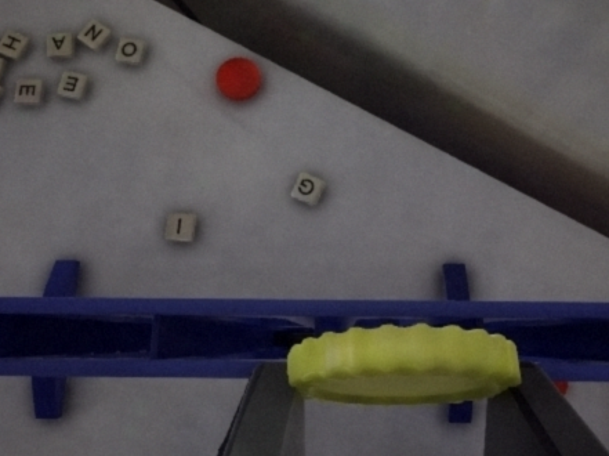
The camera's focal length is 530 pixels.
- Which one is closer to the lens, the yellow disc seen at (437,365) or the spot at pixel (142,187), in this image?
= yellow disc seen at (437,365)
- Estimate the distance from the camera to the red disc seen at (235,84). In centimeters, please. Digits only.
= 38.7
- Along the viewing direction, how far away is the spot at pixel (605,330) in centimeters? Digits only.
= 12.4
